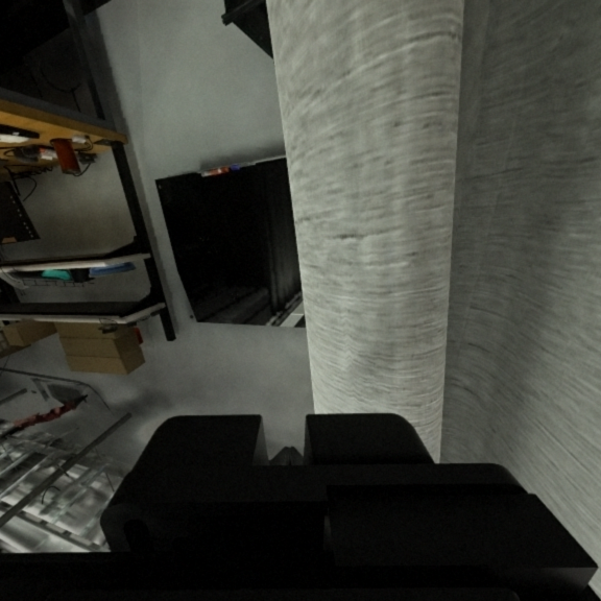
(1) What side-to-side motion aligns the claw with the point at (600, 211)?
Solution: right: 14.0 centimeters
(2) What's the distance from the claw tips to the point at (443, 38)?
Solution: ~19.8 centimeters
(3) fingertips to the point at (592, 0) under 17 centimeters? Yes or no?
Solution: no
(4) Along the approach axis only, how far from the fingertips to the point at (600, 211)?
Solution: ~1.4 centimeters
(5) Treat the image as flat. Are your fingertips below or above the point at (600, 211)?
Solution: below
